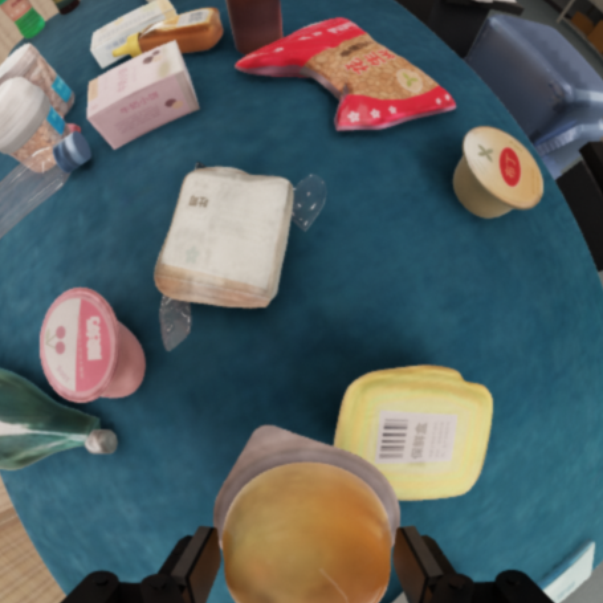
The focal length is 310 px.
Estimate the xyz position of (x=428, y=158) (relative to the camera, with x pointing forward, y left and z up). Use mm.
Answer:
(246, -113, 131)

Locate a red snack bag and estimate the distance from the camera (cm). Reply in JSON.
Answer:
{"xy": [377, 73], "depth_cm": 22.9}

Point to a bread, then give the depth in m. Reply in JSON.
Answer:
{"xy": [214, 220], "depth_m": 0.191}

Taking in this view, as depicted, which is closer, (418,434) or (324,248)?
(418,434)

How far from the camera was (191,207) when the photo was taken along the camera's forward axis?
194mm

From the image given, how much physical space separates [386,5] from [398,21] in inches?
2.06

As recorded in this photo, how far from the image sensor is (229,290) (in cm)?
18.4

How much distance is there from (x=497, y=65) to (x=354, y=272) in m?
0.474

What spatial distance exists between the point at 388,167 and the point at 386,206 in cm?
3.9

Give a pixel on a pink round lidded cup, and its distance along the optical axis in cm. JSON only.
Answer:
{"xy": [105, 347], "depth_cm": 16.3}

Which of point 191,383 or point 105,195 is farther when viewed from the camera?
point 105,195

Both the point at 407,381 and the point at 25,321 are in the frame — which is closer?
the point at 407,381

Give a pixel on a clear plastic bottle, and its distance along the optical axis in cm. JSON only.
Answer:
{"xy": [12, 202], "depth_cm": 20.6}

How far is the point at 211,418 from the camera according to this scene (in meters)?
0.211

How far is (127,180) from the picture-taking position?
0.809 ft

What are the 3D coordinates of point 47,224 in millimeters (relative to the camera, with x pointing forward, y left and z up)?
(243, 262, 86)

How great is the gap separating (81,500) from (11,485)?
0.401 feet

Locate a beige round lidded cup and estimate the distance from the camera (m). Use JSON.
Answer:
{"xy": [483, 183], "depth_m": 0.187}

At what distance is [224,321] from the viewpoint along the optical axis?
22.3cm

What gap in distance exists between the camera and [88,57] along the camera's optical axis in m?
0.295

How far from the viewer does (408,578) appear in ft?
0.250

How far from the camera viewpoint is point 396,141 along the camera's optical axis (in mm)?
249

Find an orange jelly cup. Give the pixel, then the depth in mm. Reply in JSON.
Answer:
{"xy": [298, 501], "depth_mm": 92}
